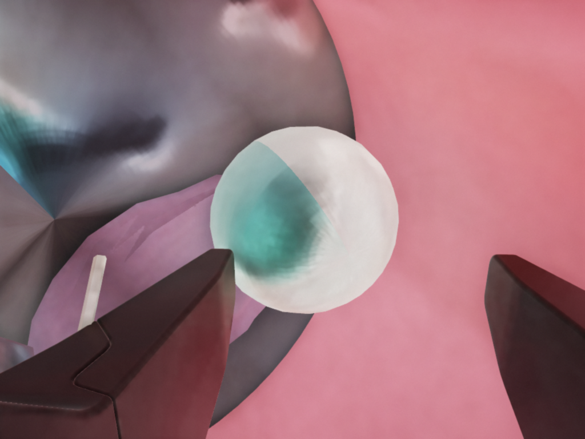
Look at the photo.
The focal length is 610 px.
Q: Is the small white ball @ (x=291, y=244) nearer to the point the photo was taken from than point (x=181, y=178)? Write 1 for yes and 0 for no.
A: 1
Q: Work out how far point (x=564, y=367) is from the small white ball @ (x=291, y=244). Report lengths in m.
A: 0.053 meters
Q: Camera distance of point (x=280, y=54), in m?
A: 0.149 meters
Q: How far back from the lens is point (x=564, y=367), in m?
A: 0.080 meters
